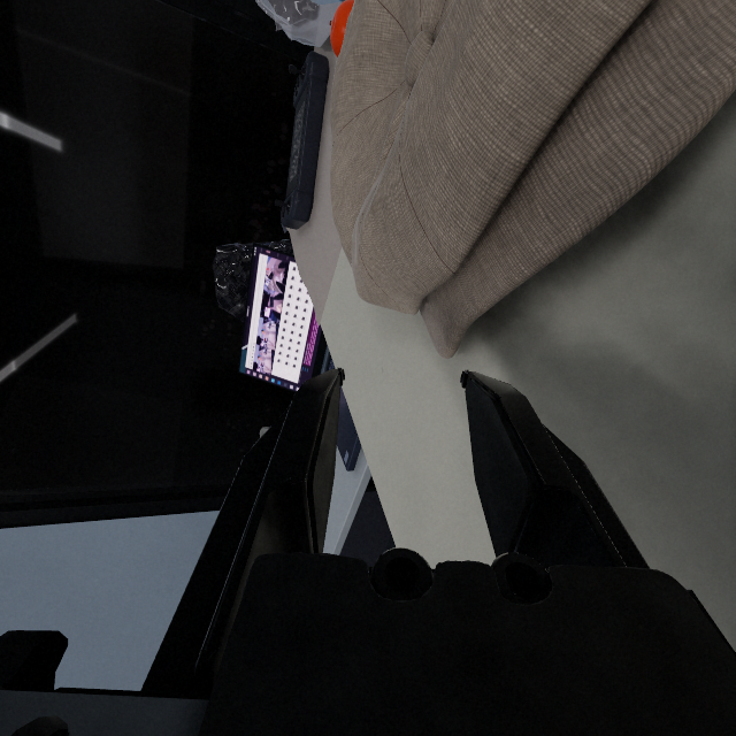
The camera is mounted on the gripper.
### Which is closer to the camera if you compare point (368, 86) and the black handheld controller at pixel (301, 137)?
The nearer one is point (368, 86).

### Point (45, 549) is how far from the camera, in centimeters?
I'd estimate 119.9 cm.

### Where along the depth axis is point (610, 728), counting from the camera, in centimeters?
Roughly 2.1 cm from the viewpoint.

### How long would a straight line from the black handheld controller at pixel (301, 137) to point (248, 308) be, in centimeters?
They're about 45.4 cm apart.

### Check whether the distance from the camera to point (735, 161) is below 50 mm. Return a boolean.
false

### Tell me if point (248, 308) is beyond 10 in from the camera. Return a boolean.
true

